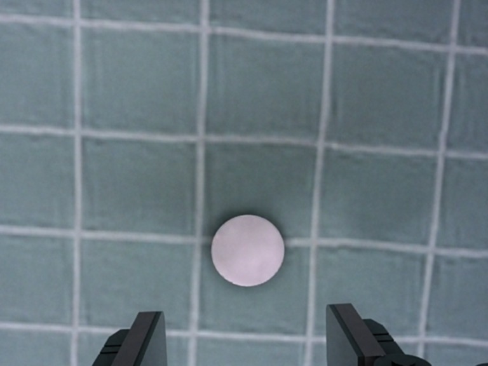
The axial distance from the jaws to the round disc is 5.4 cm.
Seen from the wrist camera, the round disc sits off the gripper axis vertically, at 1.8 cm up.
In the left-right direction, the round disc is displaced from the claw by 0.5 cm right.
The arm brings its fingertips to the surface at (23, 163) by translating the gripper 8.5 cm left, 4.8 cm up and 6.0 cm forward.
The approach-axis offset between the TCP and the surface at (141, 206) is 6.0 cm.
Along where the gripper points, the separation between its tips and the surface at (469, 200) is 6.1 cm.
